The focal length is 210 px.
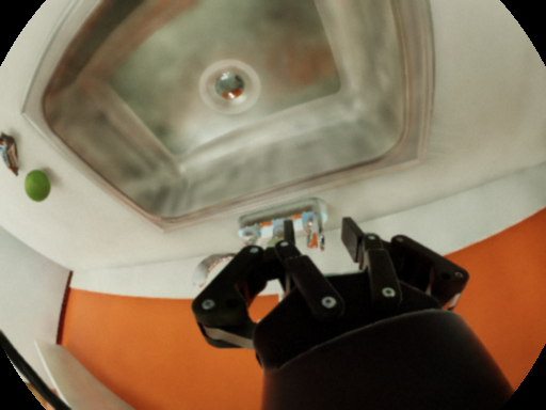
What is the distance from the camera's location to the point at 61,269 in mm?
767

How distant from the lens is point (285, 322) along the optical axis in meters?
0.07

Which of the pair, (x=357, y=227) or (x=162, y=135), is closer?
(x=357, y=227)

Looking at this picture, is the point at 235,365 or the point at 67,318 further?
the point at 67,318

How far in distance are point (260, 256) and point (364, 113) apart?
276 mm

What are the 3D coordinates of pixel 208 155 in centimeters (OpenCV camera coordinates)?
(-11.8, -9.1, 36.5)

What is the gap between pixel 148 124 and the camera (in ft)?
1.00

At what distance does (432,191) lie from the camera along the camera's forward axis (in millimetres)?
297

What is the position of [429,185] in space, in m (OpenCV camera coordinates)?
(0.261, -0.033, 0.283)

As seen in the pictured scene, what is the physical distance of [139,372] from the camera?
1.214 feet

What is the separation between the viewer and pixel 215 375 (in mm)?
320

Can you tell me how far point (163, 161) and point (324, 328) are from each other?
402mm

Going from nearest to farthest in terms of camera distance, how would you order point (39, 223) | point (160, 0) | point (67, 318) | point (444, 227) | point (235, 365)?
point (160, 0), point (444, 227), point (235, 365), point (39, 223), point (67, 318)

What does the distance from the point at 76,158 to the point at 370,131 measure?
435 millimetres

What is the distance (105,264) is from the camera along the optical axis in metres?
0.60

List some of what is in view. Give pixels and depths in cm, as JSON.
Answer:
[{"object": "faucet handle", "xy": [312, 240], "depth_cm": 27.5}, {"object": "green lime", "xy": [37, 193], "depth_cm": 19.5}]

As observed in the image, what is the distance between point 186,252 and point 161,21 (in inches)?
18.20

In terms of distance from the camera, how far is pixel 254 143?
13.42 inches
